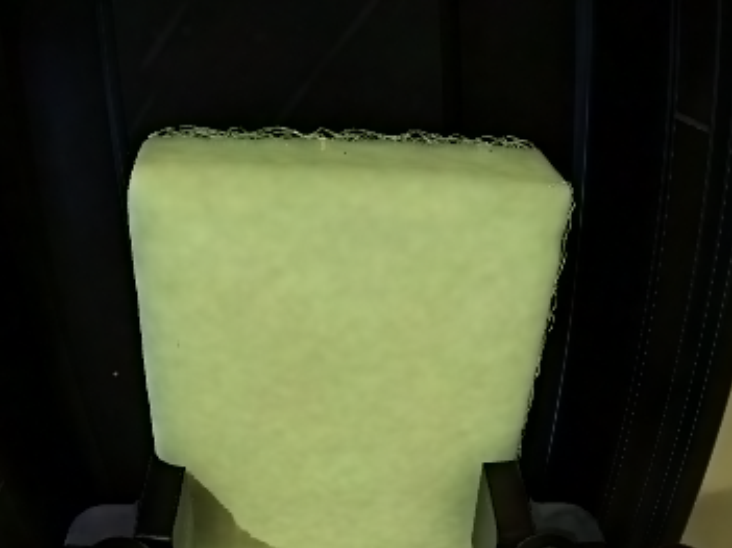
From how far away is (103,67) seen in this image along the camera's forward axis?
0.441 ft

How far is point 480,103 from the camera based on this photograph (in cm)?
14.1

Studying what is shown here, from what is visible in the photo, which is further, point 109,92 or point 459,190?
point 109,92

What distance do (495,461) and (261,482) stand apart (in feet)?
0.14

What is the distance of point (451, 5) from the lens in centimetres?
13.0

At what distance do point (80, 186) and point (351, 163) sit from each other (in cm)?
6.3

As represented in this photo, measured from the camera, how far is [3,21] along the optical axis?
0.13 metres

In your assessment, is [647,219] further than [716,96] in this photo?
Yes

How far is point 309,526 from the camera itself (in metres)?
0.15

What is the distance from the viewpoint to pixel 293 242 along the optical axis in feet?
0.38

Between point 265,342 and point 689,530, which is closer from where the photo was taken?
point 265,342

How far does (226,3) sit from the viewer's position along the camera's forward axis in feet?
0.42

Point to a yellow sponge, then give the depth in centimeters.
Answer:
(361, 446), 13.6 centimeters

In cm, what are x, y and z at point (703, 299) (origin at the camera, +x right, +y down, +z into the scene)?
(5.6, 0.5, 12.1)

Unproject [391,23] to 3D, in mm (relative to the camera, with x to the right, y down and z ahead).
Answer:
(5, -44, 131)

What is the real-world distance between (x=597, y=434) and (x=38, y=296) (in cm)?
12.3

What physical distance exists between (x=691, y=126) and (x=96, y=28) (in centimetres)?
10.4

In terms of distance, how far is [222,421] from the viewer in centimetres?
13.2
